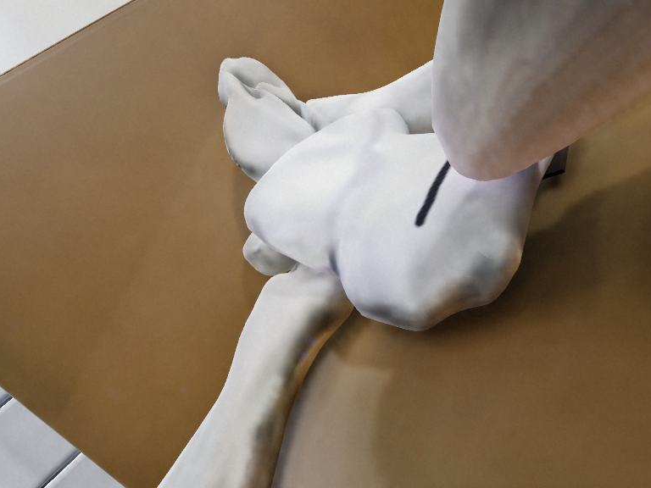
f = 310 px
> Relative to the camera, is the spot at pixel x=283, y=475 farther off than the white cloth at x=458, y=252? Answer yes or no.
yes
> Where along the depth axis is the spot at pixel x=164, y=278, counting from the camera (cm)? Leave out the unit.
20
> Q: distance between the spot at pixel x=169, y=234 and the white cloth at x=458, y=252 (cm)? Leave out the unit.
19
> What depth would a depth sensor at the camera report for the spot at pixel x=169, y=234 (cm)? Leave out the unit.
20
